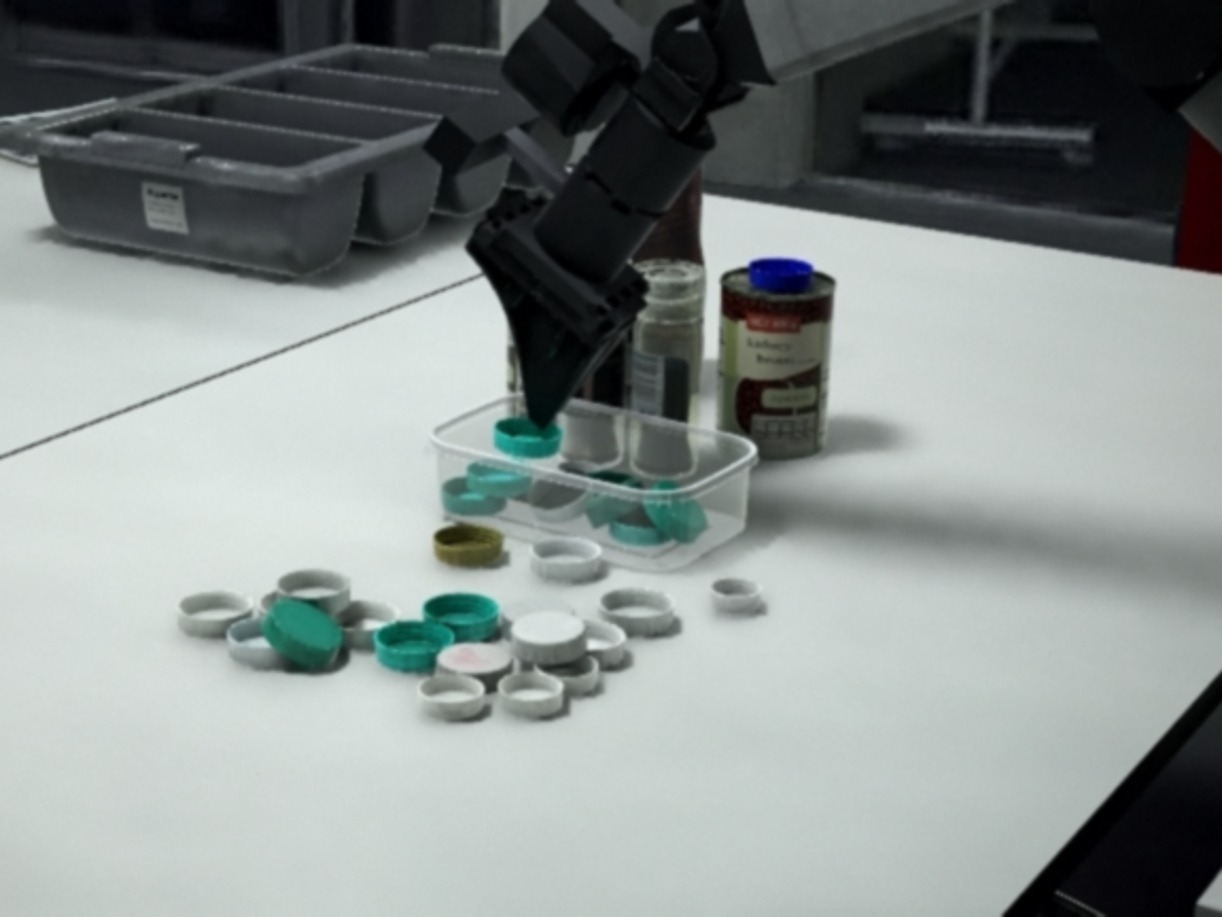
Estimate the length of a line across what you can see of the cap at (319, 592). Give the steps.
Physical span ~ 3.8 cm
Edges: (276, 592), (349, 592)
Span in pixels = 349 - 276 = 73 px
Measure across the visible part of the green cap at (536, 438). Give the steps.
Physical span ~ 4.0 cm
Edges: (494, 438), (561, 438)
Span in pixels = 561 - 494 = 67 px
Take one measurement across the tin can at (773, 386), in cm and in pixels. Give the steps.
Physical span ~ 11.2 cm
Edges: (771, 460), (777, 291)
Span in pixels = sqrt((777 - 771)**2 + (460 - 291)**2) = 169 px
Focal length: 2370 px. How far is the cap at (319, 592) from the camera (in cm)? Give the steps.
Distance = focal length * physical span / span in pixels = 2370 * 3.8 / 73 = 123.4 cm
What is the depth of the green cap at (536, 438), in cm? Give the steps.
Distance = focal length * physical span / span in pixels = 2370 * 4.0 / 67 = 141.5 cm
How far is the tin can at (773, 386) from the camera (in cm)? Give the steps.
Distance = focal length * physical span / span in pixels = 2370 * 11.2 / 169 = 157.1 cm
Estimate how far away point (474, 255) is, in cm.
136.9
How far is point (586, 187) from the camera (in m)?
1.327
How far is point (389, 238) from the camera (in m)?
2.020
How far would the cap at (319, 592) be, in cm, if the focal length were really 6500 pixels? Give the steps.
Distance = focal length * physical span / span in pixels = 6500 * 3.8 / 73 = 338.4 cm
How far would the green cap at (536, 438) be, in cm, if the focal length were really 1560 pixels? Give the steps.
Distance = focal length * physical span / span in pixels = 1560 * 4.0 / 67 = 93.1 cm
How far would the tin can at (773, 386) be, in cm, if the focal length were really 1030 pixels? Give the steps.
Distance = focal length * physical span / span in pixels = 1030 * 11.2 / 169 = 68.3 cm
